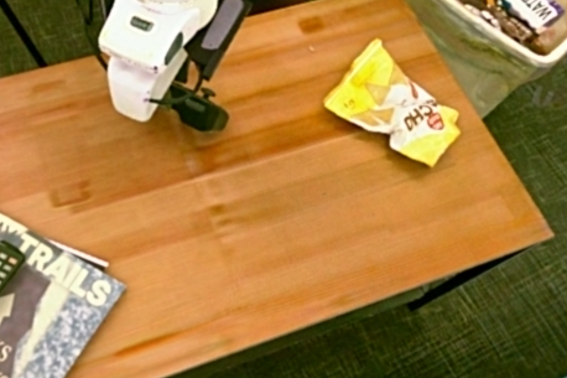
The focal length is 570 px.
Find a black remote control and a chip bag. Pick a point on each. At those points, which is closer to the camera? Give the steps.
Black remote control: at (3, 268), depth ~ 65.9 cm
Chip bag: at (433, 127), depth ~ 76.8 cm
Depths: 65.9 < 76.8
Closer to the camera: black remote control
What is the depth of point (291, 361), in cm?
110.1
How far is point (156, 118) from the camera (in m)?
0.790
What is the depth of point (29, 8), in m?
1.454
